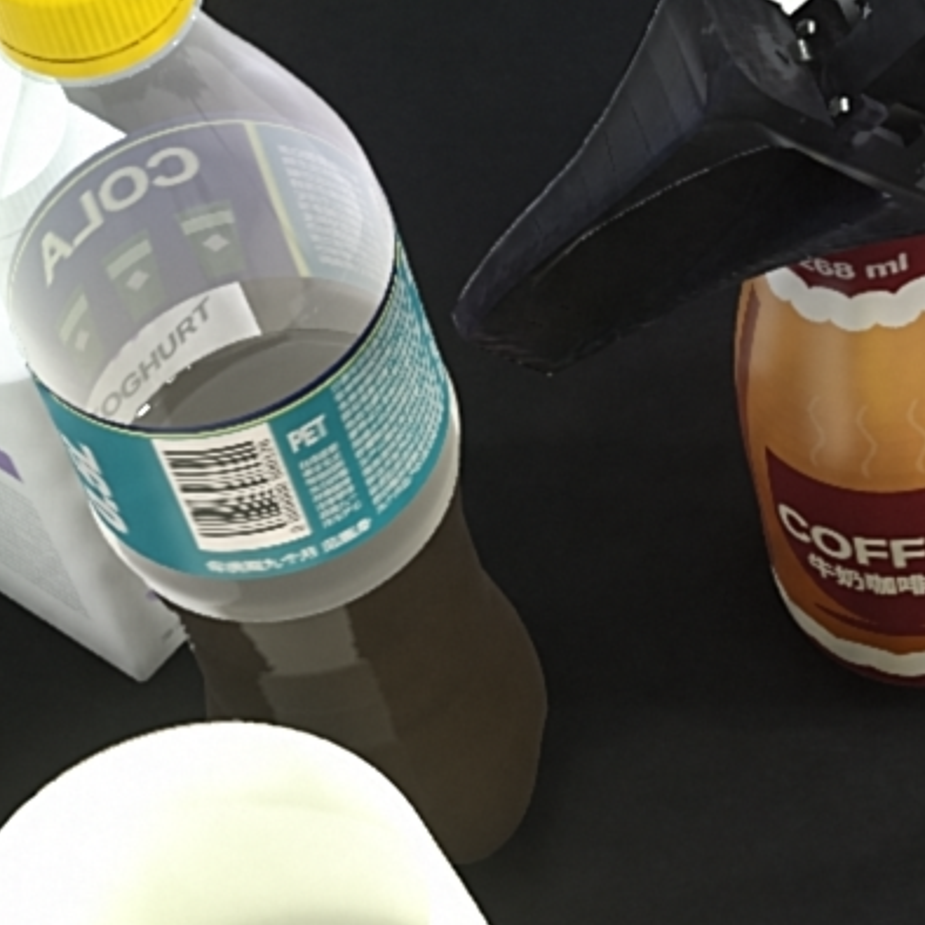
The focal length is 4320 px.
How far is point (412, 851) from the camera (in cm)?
73.9
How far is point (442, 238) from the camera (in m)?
0.89
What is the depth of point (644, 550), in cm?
84.5
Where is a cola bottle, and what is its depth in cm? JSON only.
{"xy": [289, 484], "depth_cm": 68.6}
